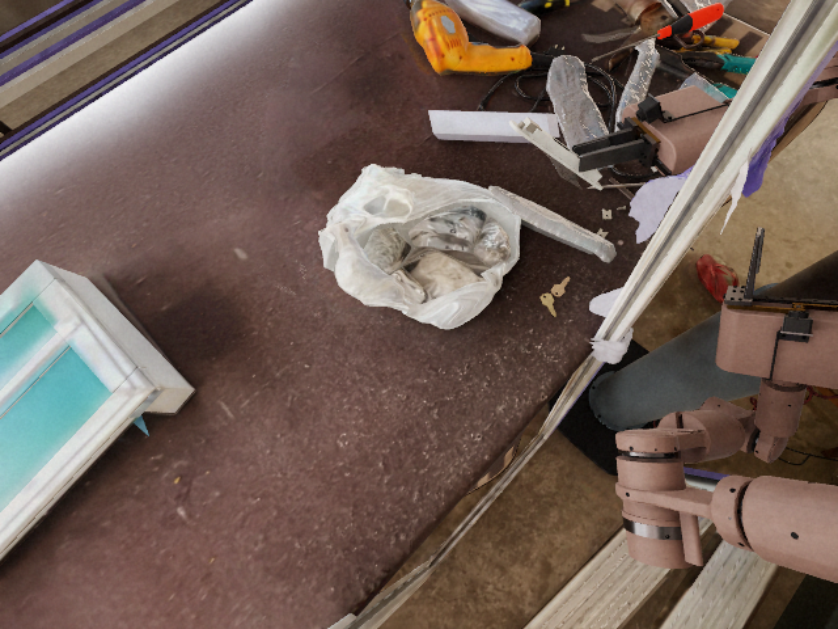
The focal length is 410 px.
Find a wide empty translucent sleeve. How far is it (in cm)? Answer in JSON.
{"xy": [575, 122], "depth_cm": 79.6}
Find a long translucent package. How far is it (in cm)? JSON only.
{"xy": [542, 224], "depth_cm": 71.5}
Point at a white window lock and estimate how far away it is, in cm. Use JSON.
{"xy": [554, 151], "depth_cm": 56.6}
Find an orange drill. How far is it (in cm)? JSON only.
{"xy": [465, 51], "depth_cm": 84.5}
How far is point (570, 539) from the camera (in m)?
1.32
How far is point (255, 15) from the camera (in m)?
1.00
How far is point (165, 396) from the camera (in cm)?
59.8
